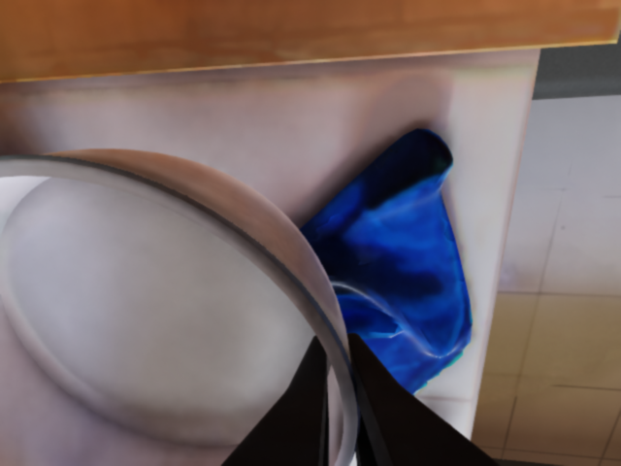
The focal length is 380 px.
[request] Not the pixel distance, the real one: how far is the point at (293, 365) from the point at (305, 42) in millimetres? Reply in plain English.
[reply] Straight-line distance, the point at (293, 365) to the point at (305, 42): 128 mm.
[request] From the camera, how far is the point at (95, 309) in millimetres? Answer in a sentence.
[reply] Looking through the camera, the point at (95, 309) is about 126 mm away.
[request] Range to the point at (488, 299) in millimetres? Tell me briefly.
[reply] The point at (488, 299) sits 226 mm from the camera.
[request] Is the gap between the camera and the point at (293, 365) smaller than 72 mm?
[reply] no
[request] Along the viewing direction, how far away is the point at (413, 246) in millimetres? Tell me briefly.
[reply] The depth of the point at (413, 246) is 209 mm.
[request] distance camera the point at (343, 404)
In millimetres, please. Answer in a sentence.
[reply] The distance from the camera to the point at (343, 404) comes out to 90 mm.
